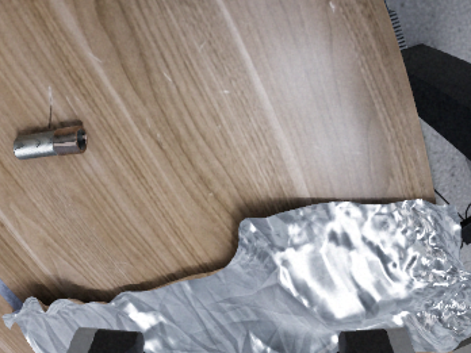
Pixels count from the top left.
Is the threaded metal cylinder at pixel 75,141 inside 0.2 m of the manipulator's finger tips?
a. No
b. Yes
Answer: a
Could you estimate how far the point at 295,195 is from the camera?
a. 0.348 m
b. 0.188 m
Answer: a
I need to center on the point at 295,195. Shift left or right?
a. right
b. left
Answer: a
